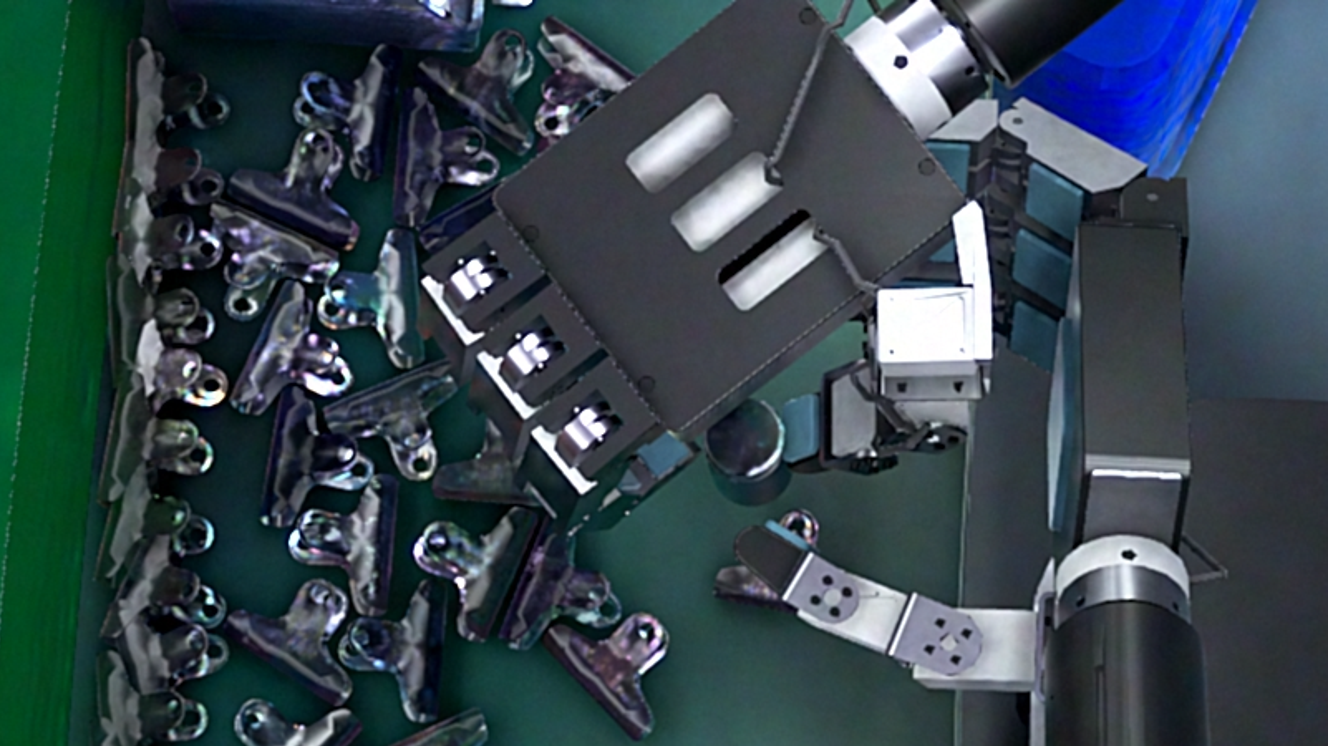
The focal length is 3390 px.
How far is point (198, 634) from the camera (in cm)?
130.1
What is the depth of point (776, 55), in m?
1.094
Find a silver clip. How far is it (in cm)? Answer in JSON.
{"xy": [276, 196], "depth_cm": 135.5}
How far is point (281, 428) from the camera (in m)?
1.333
